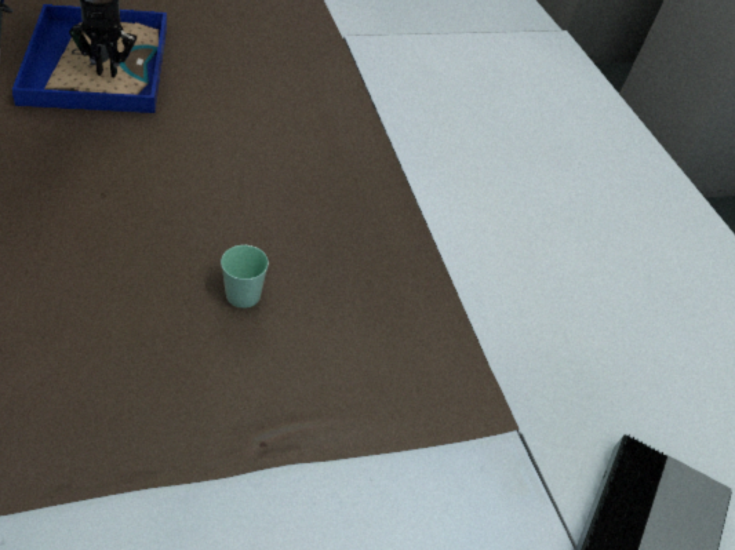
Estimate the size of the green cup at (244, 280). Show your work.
Actual span ≈ 10.5 cm
Edges: (244, 245), (244, 308)
Span in the image = 308 - 245 = 63 px
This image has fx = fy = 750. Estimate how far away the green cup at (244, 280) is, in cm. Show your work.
Depth = focal length · actual span / span in the image = 750 · 10.5 / 63 = 125.0 cm
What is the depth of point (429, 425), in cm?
113.5
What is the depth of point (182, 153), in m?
1.510
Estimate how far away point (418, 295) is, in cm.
131.2
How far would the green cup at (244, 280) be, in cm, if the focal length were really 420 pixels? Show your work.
Depth = focal length · actual span / span in the image = 420 · 10.5 / 63 = 70.0 cm
